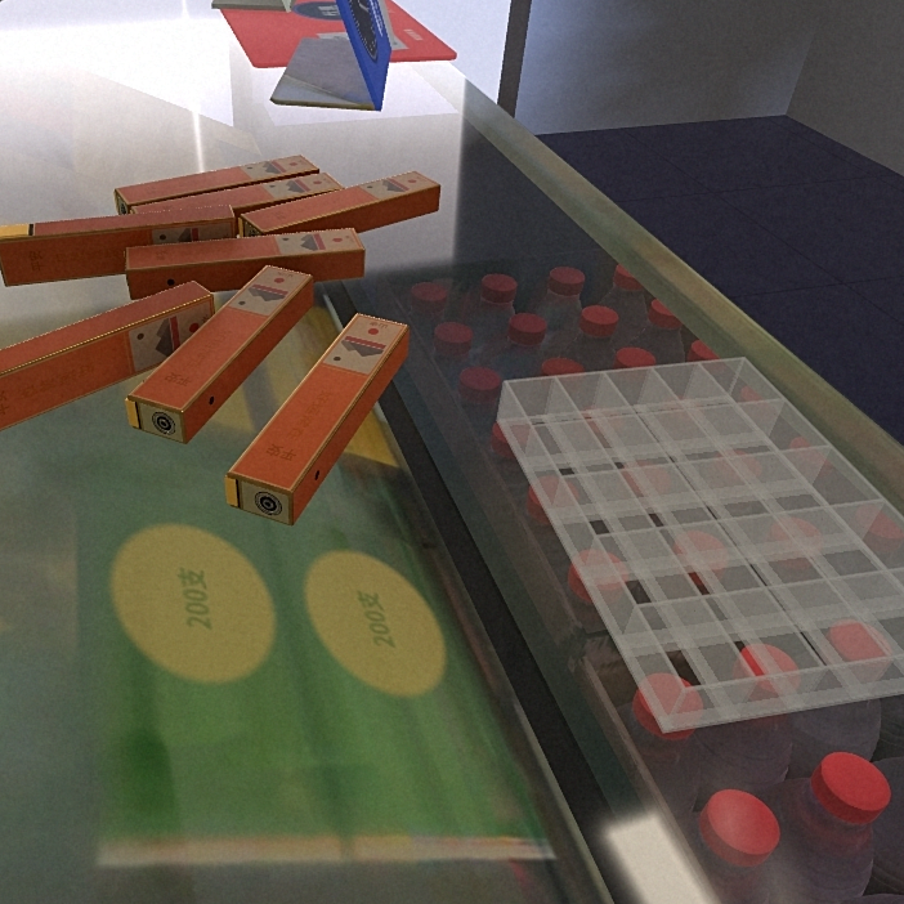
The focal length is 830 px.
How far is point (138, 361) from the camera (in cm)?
24.3
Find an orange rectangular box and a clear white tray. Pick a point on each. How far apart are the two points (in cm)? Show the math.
Orange rectangular box: at (325, 433), depth ≈ 20.8 cm
Clear white tray: at (797, 537), depth ≈ 19.1 cm
Gap across the image ≈ 11.1 cm
Depth gap = 20.8 - 19.1 = 1.7 cm
Total distance = √(gap across the image² + depth gap²) = √(11.1² + 1.7²) = 11.2 cm
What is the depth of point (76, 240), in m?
0.280
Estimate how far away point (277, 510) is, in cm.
19.7
